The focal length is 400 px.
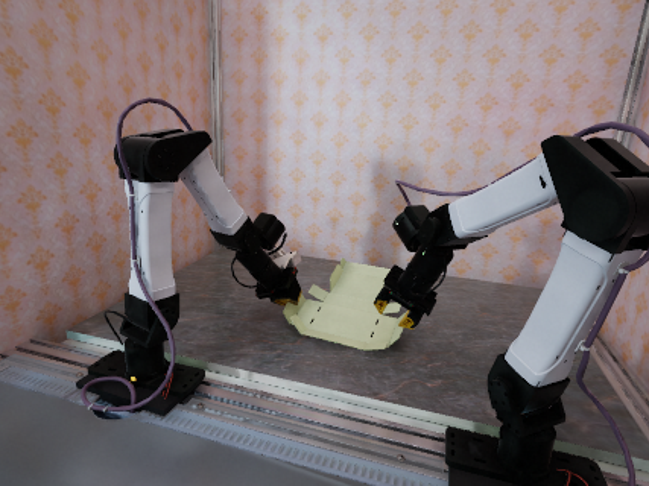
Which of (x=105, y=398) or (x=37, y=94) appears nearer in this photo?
(x=105, y=398)

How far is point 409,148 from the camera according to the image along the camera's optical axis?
1.25 meters

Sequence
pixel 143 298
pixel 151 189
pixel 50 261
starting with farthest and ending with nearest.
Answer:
pixel 50 261, pixel 143 298, pixel 151 189

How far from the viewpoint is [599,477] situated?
0.53 metres

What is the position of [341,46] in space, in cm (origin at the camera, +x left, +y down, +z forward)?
(-5.1, -60.0, 122.5)

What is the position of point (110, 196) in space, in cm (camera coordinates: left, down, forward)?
(52.8, -11.4, 98.2)

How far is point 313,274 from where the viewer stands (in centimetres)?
126.4

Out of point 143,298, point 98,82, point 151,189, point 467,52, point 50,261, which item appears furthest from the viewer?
point 467,52

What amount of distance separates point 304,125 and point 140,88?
50.1 cm

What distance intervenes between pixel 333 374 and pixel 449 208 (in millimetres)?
377

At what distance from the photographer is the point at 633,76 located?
1.02 meters

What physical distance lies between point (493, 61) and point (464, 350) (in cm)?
80.0

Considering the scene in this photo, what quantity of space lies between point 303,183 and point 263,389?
2.608 feet

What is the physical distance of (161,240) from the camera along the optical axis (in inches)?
25.63

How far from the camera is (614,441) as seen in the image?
629 mm

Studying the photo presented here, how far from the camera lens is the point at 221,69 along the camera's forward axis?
1330 millimetres

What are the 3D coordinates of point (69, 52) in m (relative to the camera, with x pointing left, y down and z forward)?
(0.531, -0.397, 0.828)

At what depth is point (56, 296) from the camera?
2.865ft

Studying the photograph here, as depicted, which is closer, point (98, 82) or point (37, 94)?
point (37, 94)

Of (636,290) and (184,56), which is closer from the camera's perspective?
(636,290)

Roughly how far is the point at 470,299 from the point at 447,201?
1.042 ft

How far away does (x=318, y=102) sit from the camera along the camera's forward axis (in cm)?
128.8

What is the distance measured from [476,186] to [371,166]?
32.6 centimetres
